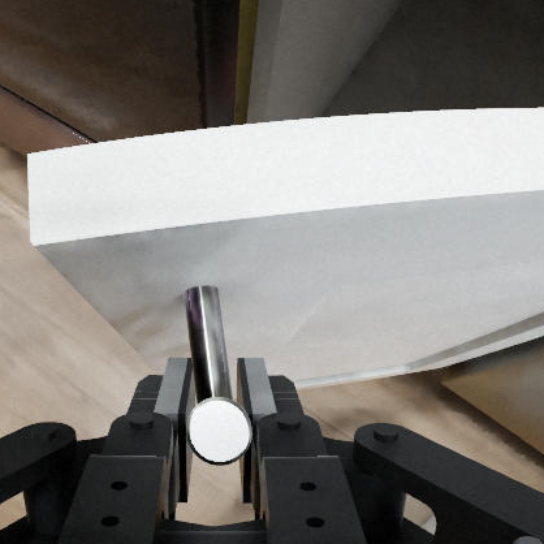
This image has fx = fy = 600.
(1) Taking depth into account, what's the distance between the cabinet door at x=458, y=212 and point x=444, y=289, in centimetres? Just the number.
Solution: 12.5
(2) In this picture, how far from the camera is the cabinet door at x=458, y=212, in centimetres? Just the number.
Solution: 10.0
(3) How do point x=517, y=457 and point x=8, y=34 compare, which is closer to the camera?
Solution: point x=8, y=34
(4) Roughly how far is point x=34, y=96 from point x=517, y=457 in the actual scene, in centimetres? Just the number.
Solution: 77.8
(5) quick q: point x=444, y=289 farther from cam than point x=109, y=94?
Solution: no
